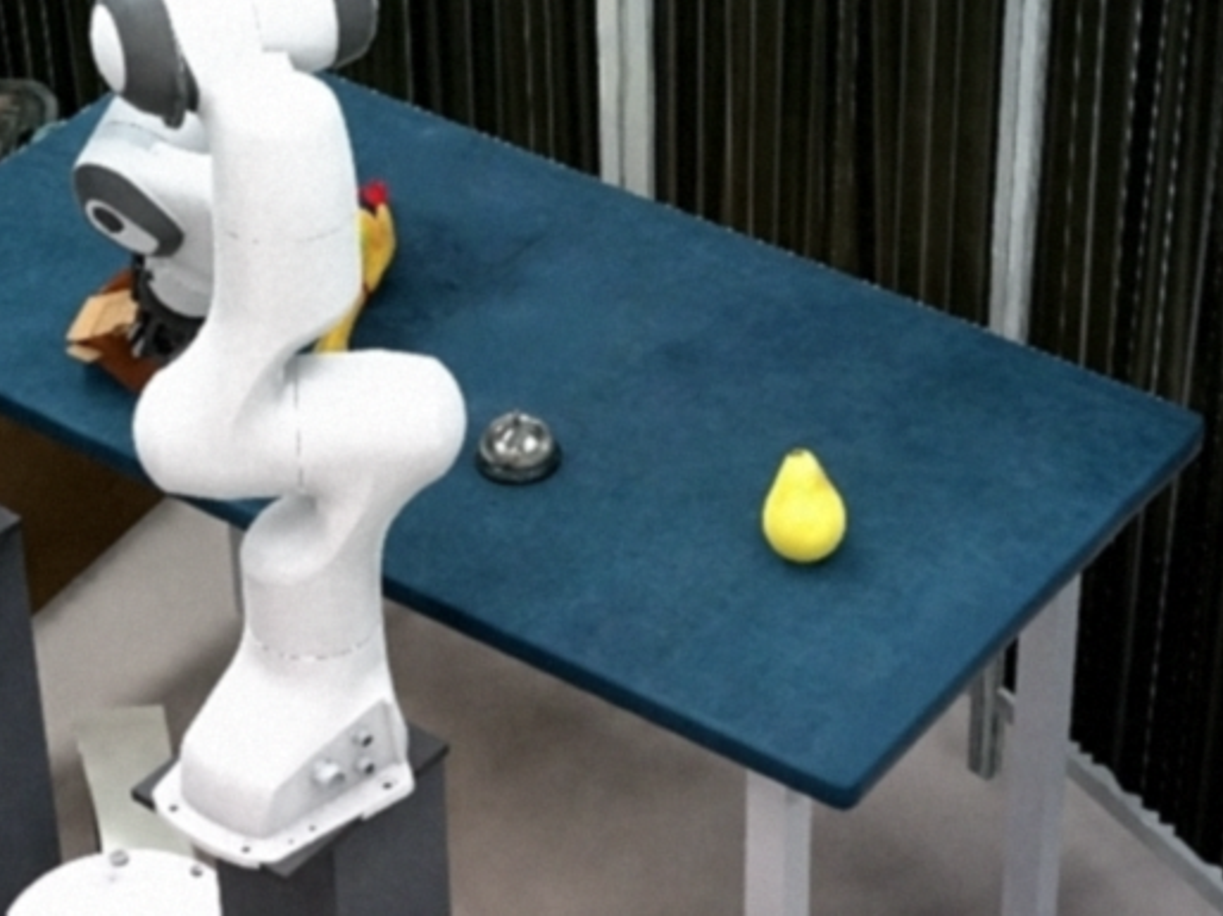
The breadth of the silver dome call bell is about 0.07 meters.
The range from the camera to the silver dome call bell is 3.54 meters.
